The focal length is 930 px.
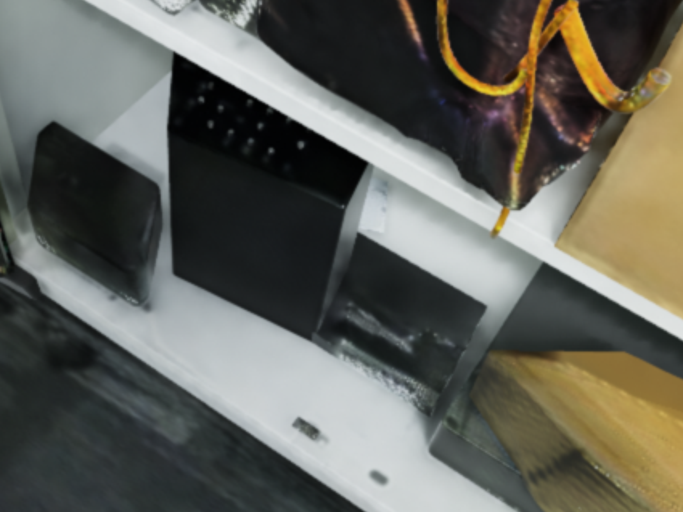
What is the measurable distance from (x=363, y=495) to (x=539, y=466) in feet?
0.64

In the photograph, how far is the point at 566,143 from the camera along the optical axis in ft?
1.61

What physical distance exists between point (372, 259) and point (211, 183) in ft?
0.81

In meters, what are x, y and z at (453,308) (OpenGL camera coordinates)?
(0.121, -0.057, -1.002)

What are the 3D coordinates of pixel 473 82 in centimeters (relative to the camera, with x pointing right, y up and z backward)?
(6.2, 8.2, -44.5)

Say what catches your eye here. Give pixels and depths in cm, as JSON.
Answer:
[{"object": "black case", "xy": [77, 214], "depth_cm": 94.0}]

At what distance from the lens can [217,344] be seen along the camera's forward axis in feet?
3.18

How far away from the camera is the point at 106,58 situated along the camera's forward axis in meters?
1.03

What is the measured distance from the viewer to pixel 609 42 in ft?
1.47

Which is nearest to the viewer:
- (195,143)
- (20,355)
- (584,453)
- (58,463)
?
(584,453)

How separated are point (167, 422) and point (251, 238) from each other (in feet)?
1.12

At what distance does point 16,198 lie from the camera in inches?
39.77

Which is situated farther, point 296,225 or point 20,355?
point 20,355

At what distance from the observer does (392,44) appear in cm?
47.2

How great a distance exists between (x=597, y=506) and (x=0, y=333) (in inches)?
30.13

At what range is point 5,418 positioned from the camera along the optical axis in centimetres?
109.4

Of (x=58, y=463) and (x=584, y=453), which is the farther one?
(x=58, y=463)

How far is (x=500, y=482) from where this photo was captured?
2.881ft
